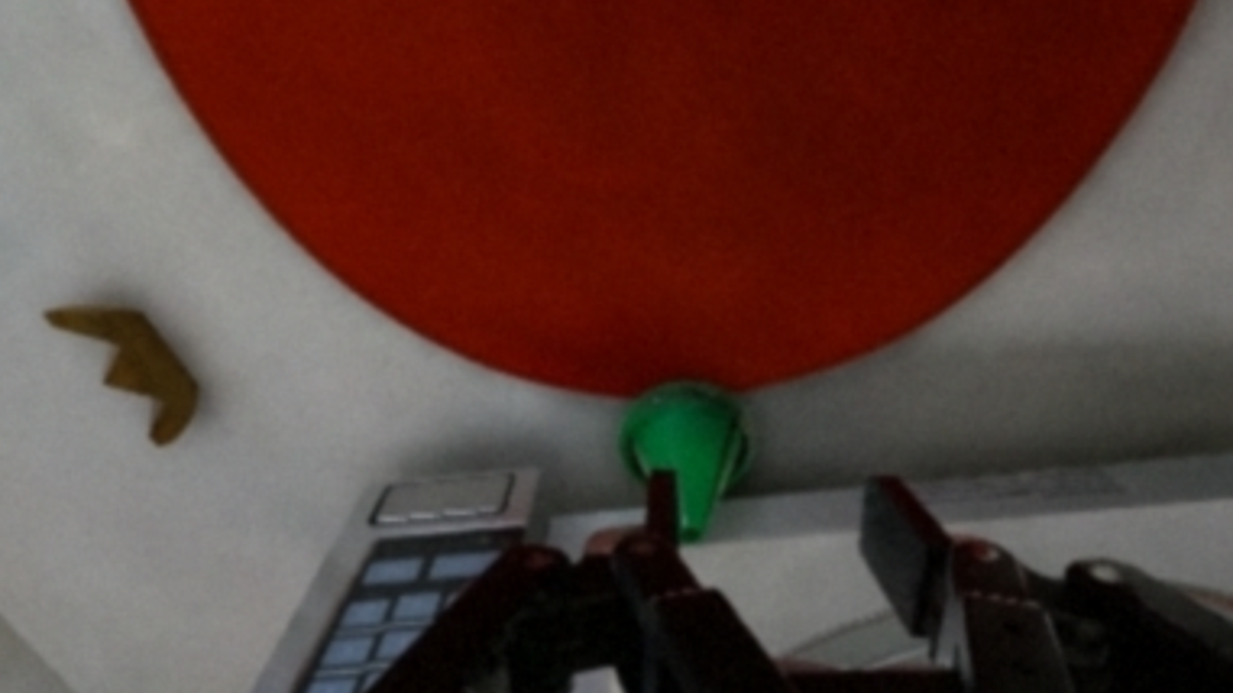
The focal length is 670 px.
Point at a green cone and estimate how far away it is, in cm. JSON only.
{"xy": [658, 419], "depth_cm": 32.5}
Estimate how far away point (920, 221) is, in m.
0.280
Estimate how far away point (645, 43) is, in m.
0.241
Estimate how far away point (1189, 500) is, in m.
0.298
